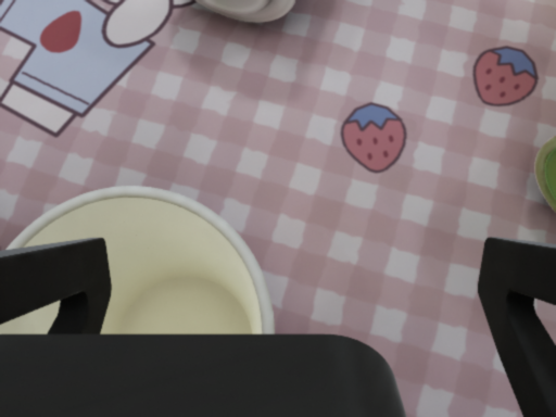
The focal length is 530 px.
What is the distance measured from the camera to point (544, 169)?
0.213 m

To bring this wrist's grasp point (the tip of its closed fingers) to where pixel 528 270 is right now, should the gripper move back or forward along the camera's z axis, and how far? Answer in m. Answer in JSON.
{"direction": "back", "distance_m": 0.023}

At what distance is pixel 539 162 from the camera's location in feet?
0.686

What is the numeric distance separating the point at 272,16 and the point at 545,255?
18.4 centimetres

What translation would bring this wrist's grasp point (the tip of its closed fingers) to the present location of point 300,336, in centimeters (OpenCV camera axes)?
(-0.2, -0.3, -8.2)

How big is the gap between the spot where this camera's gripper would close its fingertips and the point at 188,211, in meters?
0.032

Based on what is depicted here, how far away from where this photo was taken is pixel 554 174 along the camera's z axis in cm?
21.0

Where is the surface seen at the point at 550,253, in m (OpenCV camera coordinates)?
(0.047, 0.008, 0.092)

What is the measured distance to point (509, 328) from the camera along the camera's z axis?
4.23 inches

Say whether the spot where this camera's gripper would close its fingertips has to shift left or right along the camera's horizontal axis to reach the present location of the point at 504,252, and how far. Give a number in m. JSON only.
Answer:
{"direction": "right", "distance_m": 0.043}

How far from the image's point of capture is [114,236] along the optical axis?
160 millimetres

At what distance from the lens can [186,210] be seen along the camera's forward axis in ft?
0.447

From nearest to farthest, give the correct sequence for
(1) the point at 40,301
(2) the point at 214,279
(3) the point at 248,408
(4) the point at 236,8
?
(3) the point at 248,408 < (1) the point at 40,301 < (2) the point at 214,279 < (4) the point at 236,8

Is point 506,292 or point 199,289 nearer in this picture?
point 506,292

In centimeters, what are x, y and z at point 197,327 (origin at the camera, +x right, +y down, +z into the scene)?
(-3.2, 4.7, 21.0)

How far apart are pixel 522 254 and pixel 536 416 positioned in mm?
30

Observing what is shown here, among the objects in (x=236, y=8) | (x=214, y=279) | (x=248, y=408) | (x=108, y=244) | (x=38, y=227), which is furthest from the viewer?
(x=236, y=8)

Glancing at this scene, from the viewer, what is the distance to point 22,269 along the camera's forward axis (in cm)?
8.3

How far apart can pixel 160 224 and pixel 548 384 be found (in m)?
0.106

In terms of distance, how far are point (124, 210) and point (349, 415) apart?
0.399 ft

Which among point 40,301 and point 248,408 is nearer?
point 248,408

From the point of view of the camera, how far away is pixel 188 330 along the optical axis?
0.210 meters

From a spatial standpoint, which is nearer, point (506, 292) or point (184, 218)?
point (506, 292)

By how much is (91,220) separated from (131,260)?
40mm

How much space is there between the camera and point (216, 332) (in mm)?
210

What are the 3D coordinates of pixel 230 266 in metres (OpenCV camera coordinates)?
(-0.014, 0.018, 0.163)
